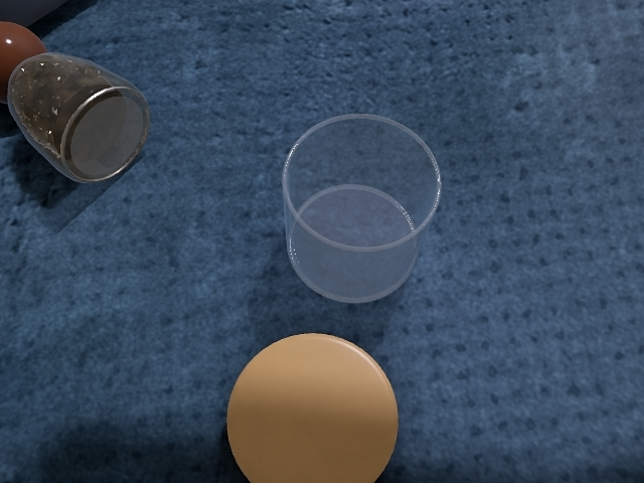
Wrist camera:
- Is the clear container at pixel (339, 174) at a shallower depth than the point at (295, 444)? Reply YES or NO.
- NO
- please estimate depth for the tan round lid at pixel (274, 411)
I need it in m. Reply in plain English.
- From the lens, the tan round lid at pixel (274, 411) is about 0.144 metres away.
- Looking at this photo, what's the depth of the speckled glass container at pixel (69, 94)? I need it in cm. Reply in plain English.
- The speckled glass container at pixel (69, 94) sits 16.1 centimetres from the camera.
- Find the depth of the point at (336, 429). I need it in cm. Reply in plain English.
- From where the picture was taken, the point at (336, 429) is about 14.2 centimetres away.
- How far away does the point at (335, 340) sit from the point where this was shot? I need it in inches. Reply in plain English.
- From the lens, the point at (335, 340) is about 5.9 inches away.
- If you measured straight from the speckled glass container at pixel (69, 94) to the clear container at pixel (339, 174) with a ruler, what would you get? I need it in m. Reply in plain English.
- The distance separating the speckled glass container at pixel (69, 94) and the clear container at pixel (339, 174) is roughly 0.073 metres.
